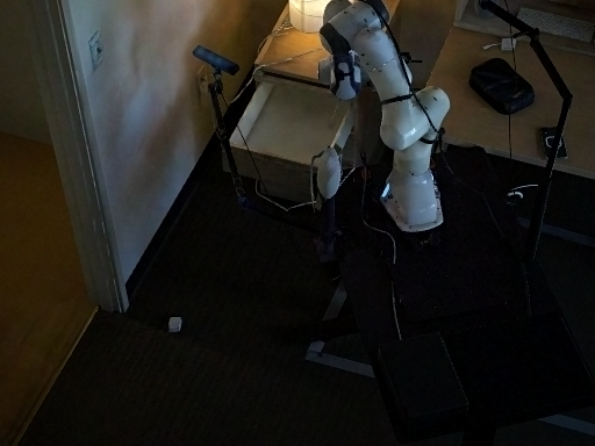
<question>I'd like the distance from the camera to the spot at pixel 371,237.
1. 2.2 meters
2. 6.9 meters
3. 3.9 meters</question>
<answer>3. 3.9 meters</answer>
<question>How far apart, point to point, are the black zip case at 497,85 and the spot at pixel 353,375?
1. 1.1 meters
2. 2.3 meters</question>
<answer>1. 1.1 meters</answer>
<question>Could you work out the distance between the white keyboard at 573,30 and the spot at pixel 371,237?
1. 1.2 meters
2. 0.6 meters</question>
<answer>1. 1.2 meters</answer>
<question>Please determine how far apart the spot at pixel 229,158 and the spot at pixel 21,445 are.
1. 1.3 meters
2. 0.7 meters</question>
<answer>1. 1.3 meters</answer>
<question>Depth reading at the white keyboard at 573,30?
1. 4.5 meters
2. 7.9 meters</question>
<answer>1. 4.5 meters</answer>
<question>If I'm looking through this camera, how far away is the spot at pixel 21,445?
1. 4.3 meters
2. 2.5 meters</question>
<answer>1. 4.3 meters</answer>
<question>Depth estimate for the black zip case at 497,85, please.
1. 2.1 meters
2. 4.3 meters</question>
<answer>2. 4.3 meters</answer>
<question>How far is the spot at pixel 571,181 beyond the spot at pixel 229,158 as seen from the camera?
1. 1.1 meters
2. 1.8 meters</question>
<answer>1. 1.1 meters</answer>
